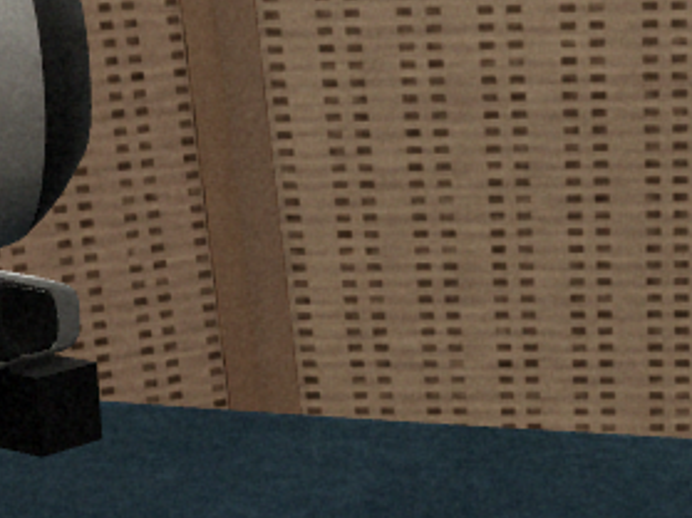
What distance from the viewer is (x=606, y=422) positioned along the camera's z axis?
1703 millimetres

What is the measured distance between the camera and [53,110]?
1.548 ft

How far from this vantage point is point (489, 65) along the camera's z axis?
1645 mm

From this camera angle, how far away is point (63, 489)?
108.2cm

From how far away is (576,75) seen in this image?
1639 mm

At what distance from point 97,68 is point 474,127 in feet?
1.042

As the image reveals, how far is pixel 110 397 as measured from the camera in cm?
165.9

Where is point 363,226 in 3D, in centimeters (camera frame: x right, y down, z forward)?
(1.5, -2.8, 168.8)

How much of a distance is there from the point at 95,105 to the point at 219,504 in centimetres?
63.6

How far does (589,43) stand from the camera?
1633 millimetres

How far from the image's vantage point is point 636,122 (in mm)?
1643

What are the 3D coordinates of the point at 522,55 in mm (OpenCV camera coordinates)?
(146, -169, 1640)

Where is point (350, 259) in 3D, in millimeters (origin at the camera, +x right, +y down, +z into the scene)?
(4, 0, 1695)

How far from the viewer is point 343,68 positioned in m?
1.658
